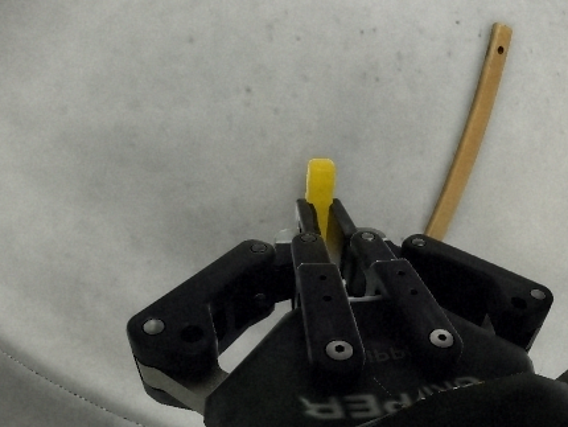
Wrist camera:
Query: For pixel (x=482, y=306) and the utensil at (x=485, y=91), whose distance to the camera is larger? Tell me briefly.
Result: The utensil at (x=485, y=91).
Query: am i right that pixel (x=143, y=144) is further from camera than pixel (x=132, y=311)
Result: no
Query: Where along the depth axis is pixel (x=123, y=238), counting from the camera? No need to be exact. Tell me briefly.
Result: Pixel (x=123, y=238) sits about 21 cm away.
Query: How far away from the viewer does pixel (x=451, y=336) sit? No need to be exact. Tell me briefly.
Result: 8 cm.
